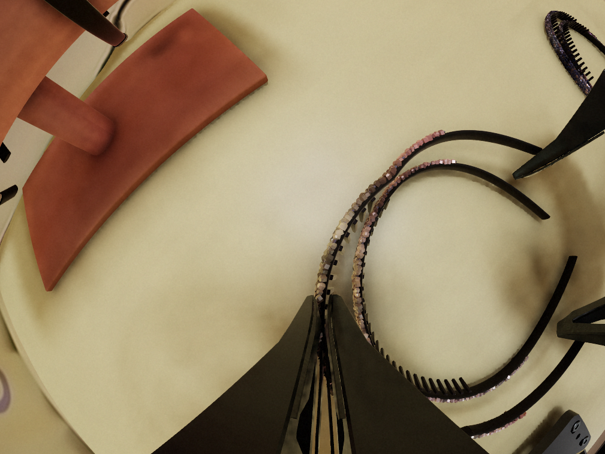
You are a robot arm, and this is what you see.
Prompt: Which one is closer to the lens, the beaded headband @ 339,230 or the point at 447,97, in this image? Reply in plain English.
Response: The beaded headband @ 339,230 sits closer.

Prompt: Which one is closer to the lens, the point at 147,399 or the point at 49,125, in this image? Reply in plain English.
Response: The point at 49,125 sits closer.

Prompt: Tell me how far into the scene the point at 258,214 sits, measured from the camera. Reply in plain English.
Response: 5.6 inches from the camera.

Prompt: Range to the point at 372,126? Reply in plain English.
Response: 5.5 inches from the camera.

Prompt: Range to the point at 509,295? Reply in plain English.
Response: I'd estimate 4.8 inches.

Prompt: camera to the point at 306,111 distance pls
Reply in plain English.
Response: Roughly 5.7 inches.

